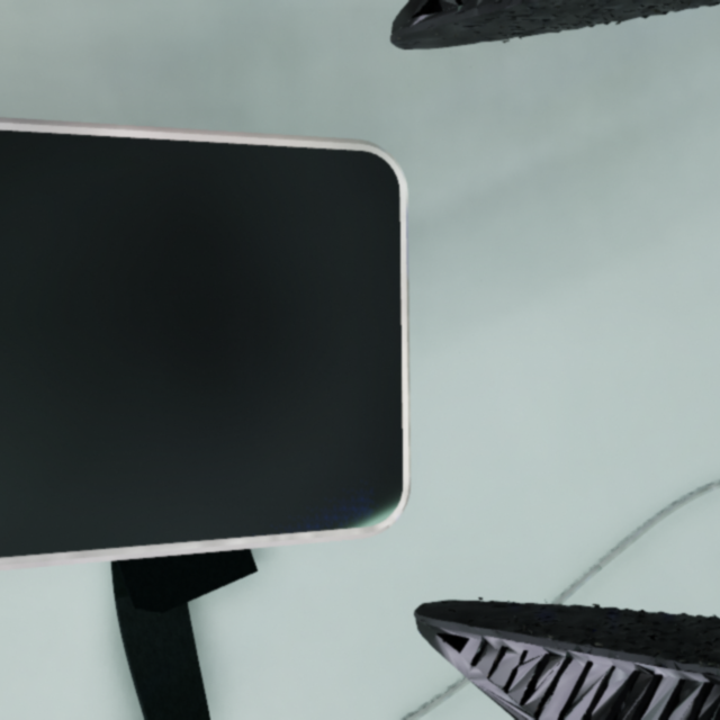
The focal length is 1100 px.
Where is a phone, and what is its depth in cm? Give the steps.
Location: (228, 401)
Edge pixels: (53, 120), (53, 565)
Size in pixels = 565 − 120 = 445 px
Actual size ≈ 7.5 cm
Distance = focal length × actual size / size in pixels = 1100 × 7.5 / 445 = 18.5 cm
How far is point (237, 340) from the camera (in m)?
0.20
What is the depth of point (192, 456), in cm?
19.5
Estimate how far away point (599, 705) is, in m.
0.16
